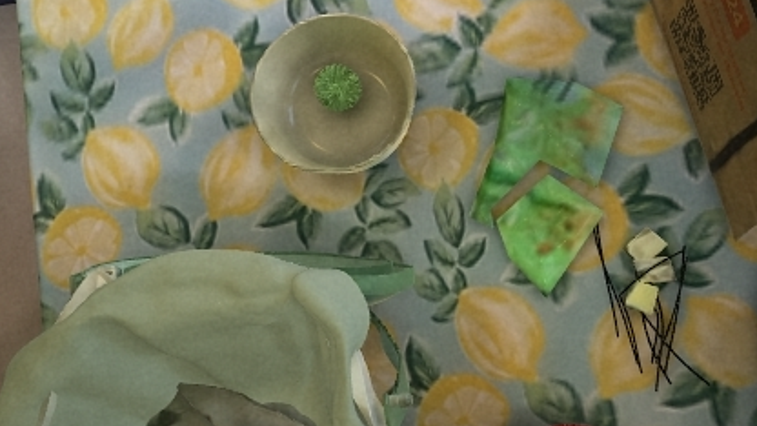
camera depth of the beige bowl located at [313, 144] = 1.3 meters.
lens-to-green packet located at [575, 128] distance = 1.2 meters.
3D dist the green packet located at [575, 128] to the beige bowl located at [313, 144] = 0.2 meters.
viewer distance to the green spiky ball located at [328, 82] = 1.2 meters.
